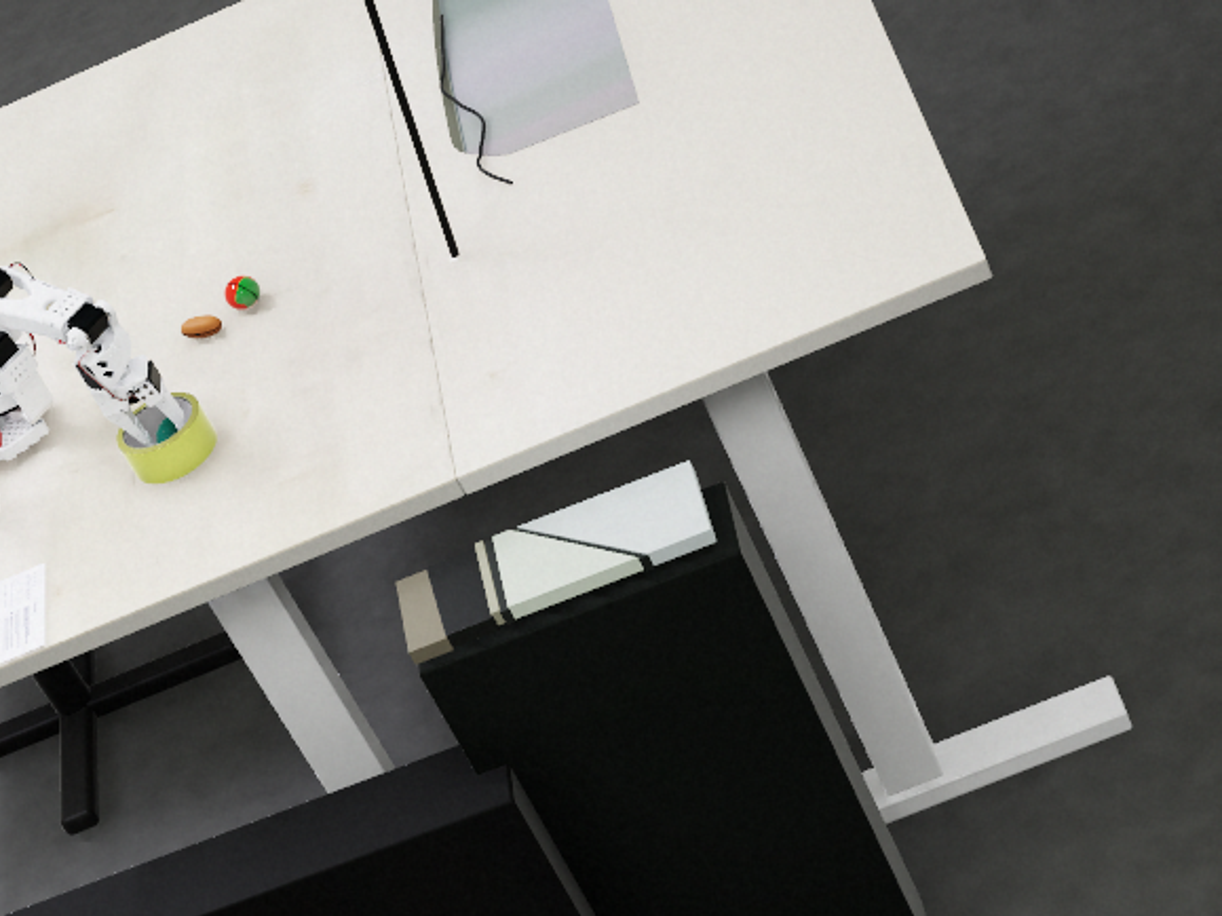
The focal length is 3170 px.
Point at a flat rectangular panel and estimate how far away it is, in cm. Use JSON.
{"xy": [549, 47], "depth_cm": 372.6}
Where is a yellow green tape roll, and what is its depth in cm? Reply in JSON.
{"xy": [180, 446], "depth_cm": 335.4}
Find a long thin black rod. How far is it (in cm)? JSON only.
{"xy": [450, 239], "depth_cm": 345.5}
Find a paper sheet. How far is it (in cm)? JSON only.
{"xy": [9, 608], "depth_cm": 332.2}
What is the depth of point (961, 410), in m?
4.16
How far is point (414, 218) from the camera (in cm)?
357.2
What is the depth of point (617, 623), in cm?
311.1
